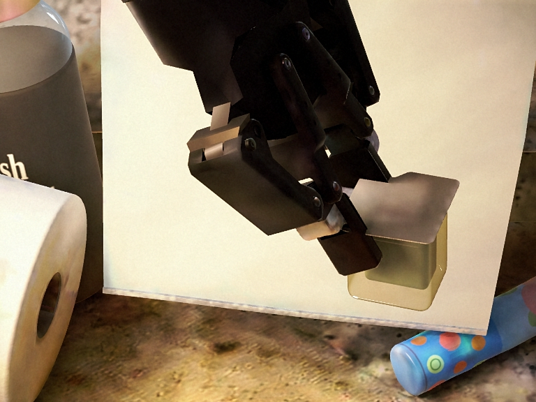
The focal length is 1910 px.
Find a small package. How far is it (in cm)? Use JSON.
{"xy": [410, 266], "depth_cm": 83.2}
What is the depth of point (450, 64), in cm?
100.9
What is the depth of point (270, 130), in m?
0.802
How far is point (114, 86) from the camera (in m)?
1.047
